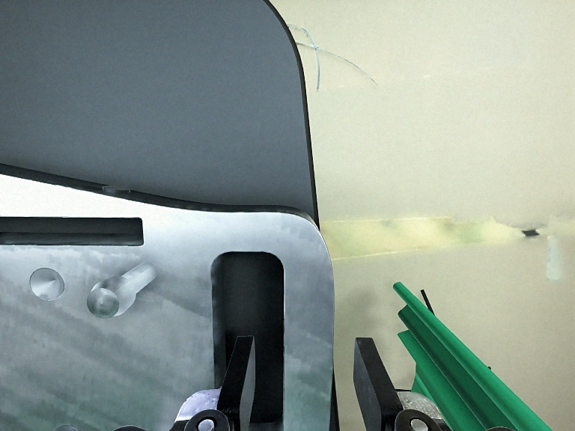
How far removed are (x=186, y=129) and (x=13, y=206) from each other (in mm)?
68

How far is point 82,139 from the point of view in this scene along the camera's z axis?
118mm

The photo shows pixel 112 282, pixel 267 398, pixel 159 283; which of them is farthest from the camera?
pixel 267 398

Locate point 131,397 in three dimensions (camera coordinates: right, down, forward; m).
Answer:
(-0.065, 0.076, 0.115)

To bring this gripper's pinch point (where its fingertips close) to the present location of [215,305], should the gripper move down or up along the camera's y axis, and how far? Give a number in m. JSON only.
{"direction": "up", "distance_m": 0.024}

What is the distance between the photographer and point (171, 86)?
11.5cm

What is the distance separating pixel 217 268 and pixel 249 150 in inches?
2.04

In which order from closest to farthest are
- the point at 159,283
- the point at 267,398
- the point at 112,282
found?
1. the point at 112,282
2. the point at 159,283
3. the point at 267,398

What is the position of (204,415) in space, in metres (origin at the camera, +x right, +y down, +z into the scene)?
(-0.023, 0.055, 0.076)

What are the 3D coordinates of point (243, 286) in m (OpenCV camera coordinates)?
(-0.020, 0.033, 0.129)

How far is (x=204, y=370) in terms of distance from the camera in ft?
0.370

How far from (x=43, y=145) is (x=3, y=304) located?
0.066 metres

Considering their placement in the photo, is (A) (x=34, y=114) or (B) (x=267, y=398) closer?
(A) (x=34, y=114)

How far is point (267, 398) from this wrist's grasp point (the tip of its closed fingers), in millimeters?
40

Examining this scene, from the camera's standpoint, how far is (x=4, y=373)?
0.113 metres

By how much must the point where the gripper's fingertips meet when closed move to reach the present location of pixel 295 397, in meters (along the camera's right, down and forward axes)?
(-0.004, 0.015, -0.006)

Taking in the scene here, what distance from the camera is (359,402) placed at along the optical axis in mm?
107

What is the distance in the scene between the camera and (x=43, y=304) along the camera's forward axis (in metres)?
0.108

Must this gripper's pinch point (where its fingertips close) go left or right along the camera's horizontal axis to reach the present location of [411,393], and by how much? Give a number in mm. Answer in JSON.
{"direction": "right", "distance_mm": 33}

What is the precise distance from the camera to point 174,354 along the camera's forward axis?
0.112 m

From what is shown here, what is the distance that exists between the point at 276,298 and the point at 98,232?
8.6 centimetres

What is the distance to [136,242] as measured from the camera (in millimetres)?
109

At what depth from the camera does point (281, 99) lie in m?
0.116

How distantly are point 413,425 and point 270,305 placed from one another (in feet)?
0.236

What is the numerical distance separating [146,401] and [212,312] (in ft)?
0.162

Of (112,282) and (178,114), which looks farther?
(178,114)
